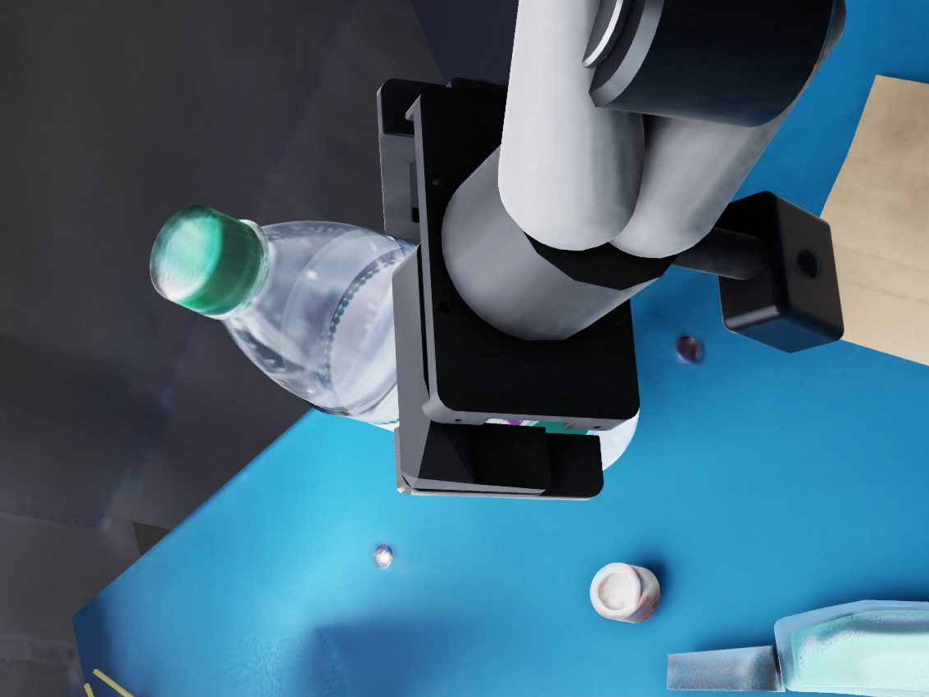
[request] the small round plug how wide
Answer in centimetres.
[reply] 2.7 cm
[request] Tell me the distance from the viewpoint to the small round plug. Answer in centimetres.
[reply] 58.2 cm
